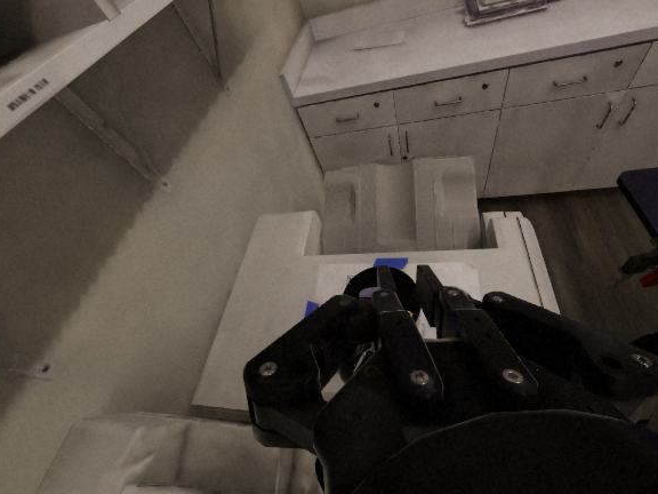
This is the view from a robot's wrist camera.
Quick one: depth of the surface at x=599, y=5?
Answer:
That's 0.97 metres.
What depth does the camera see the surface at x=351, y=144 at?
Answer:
1.41 metres from the camera.
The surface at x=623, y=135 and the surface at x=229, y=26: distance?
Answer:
roughly 1.65 metres
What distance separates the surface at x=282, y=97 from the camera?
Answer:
It's roughly 1.22 metres from the lens.
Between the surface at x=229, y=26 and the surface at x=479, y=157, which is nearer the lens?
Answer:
The surface at x=229, y=26, by the look of it.
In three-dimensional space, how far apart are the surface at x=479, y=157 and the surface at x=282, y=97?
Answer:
My estimate is 0.99 metres.
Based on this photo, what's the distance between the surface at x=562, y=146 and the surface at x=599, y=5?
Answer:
My estimate is 0.52 metres.
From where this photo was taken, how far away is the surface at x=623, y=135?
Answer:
About 1.11 metres from the camera.
